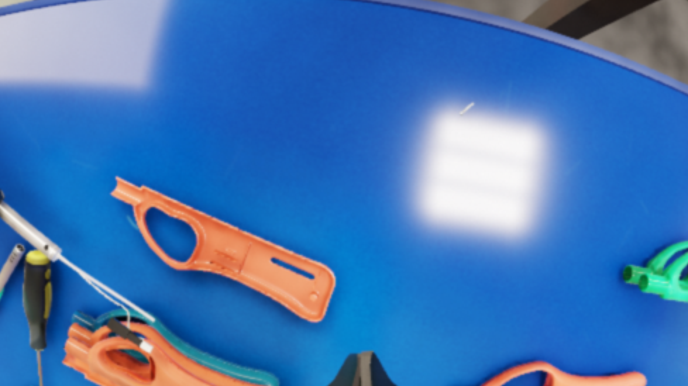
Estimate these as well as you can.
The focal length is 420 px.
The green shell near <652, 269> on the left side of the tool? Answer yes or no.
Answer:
No.
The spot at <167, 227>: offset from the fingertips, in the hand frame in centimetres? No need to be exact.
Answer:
left 12 / up 5 / forward 9
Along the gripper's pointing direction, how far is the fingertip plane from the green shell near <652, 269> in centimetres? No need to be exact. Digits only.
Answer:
8
